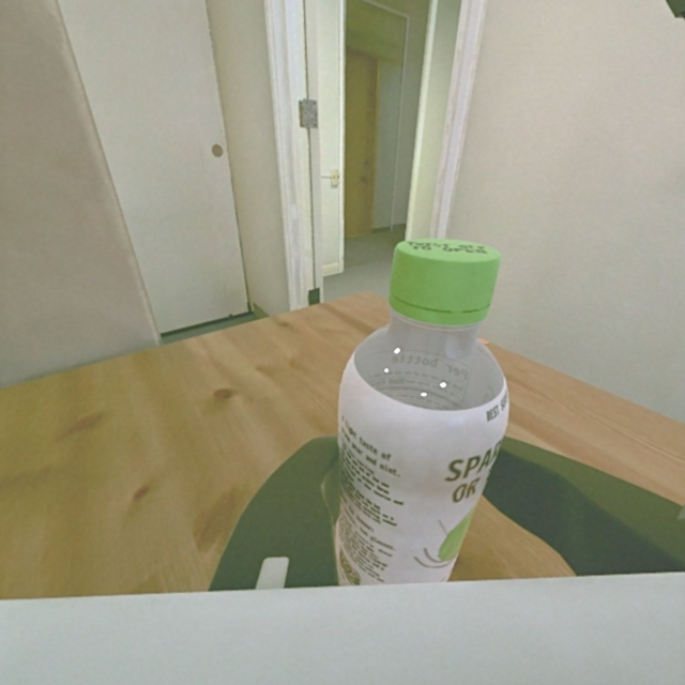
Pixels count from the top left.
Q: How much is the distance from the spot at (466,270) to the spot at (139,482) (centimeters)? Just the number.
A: 35
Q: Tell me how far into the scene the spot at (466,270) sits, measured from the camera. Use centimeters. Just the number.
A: 8
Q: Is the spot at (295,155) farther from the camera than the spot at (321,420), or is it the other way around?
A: spot at (295,155)
